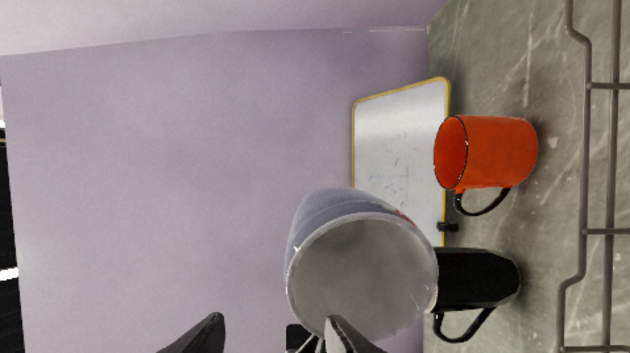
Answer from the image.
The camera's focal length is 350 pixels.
the orange cup at column 463, row 150 left/right of gripper: Right.
depth of the dark wire dish rack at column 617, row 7: 24 cm.
measured fingertip distance to the blue-grey cup at column 339, row 245: 10 cm.
fingertip-to-pixel column 471, row 265 lateral offset: Right 22 cm.
finger-to-pixel column 618, row 237 gap: 34 cm.
sideways offset of the dark wire dish rack from fingertips: Right 23 cm.
fingertip-to-pixel column 515, row 319 distance: 43 cm.
